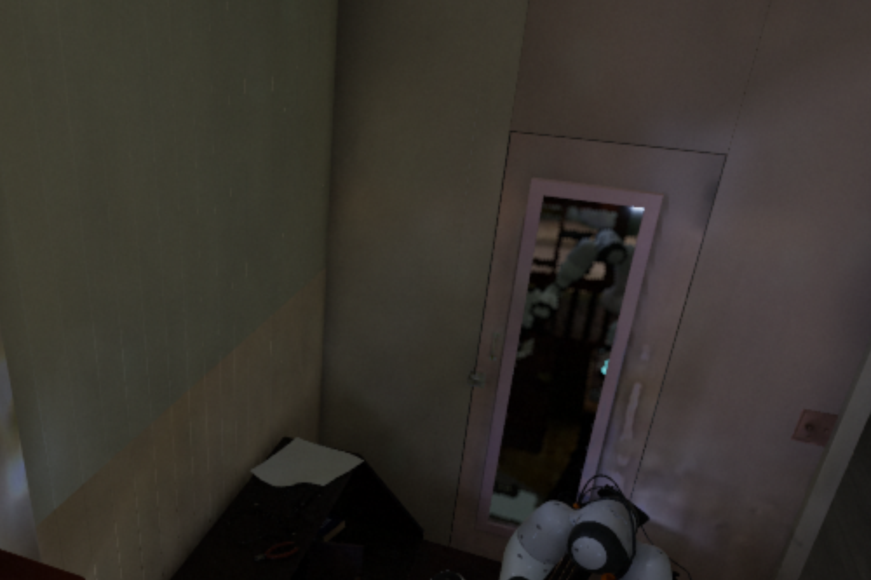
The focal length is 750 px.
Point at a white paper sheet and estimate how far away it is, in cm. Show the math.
Location: (290, 458)
Edge pixels: (263, 461), (362, 461)
Size in the image = 362 - 263 = 99 px
Actual size ~ 31.0 cm
Depth = focal length * actual size / size in the image = 750 * 31.0 / 99 = 234.8 cm
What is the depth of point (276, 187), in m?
2.095
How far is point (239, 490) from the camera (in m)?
2.273
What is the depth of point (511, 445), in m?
2.704
